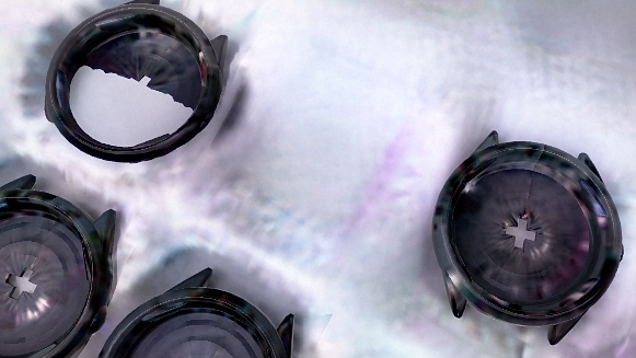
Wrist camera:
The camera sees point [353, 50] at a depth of 15.3 cm.
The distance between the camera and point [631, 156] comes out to 13.6 cm.
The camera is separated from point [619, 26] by 14.6 cm.
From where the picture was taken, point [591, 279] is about 12.7 cm away.
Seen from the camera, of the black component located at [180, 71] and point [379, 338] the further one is the black component located at [180, 71].
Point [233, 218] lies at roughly 13.7 cm from the camera.
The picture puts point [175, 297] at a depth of 13.1 cm.
